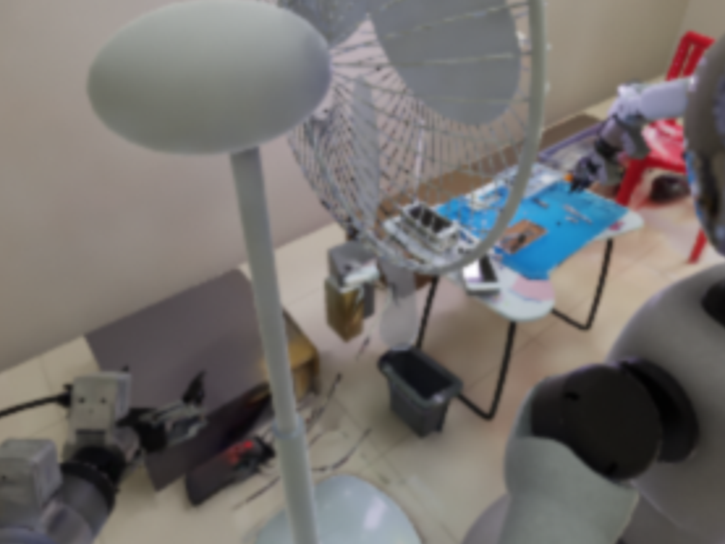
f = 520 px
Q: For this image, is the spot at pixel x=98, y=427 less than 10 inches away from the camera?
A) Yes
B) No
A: B) No
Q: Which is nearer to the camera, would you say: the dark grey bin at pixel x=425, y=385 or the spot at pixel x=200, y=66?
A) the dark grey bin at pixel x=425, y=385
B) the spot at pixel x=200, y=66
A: B) the spot at pixel x=200, y=66
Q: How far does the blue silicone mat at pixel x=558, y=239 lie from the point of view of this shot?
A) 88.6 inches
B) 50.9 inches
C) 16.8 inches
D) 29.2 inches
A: B) 50.9 inches
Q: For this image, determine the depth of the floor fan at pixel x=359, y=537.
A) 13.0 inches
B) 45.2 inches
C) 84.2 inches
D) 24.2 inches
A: B) 45.2 inches
